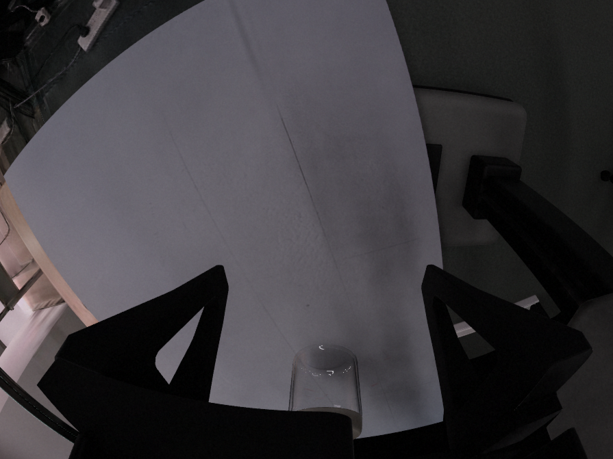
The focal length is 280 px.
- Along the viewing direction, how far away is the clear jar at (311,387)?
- I'd say 27.3 cm.
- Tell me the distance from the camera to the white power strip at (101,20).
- 60.3 cm from the camera.
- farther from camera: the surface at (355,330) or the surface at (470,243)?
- Farther: the surface at (470,243)
